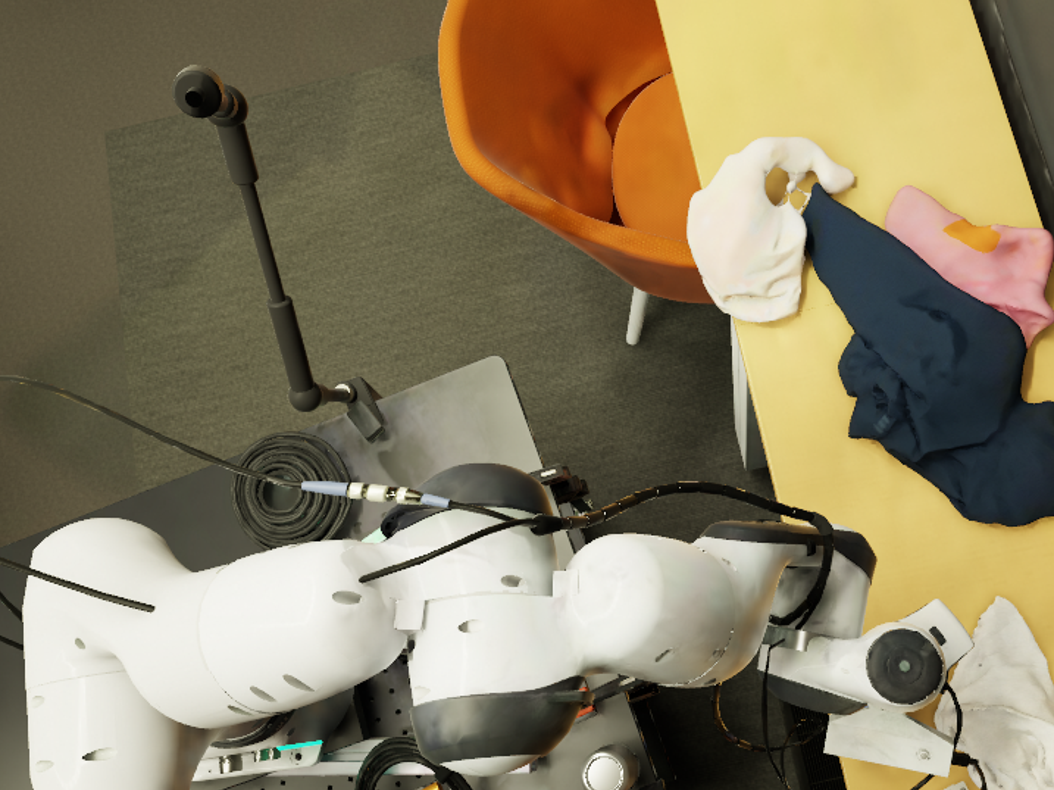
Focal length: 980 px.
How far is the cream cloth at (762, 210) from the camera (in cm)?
137.1
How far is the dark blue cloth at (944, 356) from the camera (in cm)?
128.4
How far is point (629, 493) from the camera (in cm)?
212.0
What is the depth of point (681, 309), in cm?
220.0
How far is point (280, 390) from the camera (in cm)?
223.3
